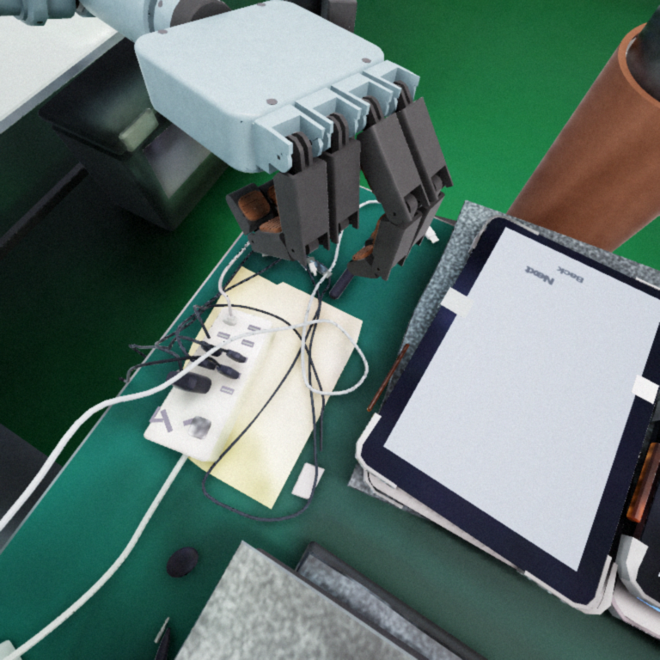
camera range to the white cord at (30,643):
0.244 metres
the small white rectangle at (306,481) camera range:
0.297 metres
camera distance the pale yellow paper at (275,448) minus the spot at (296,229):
0.127 metres
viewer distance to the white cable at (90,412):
0.183 metres
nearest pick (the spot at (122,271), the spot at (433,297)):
the spot at (433,297)
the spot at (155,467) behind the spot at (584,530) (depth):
0.080 metres
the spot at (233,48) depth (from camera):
0.182 metres
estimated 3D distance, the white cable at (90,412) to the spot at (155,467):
0.148 metres
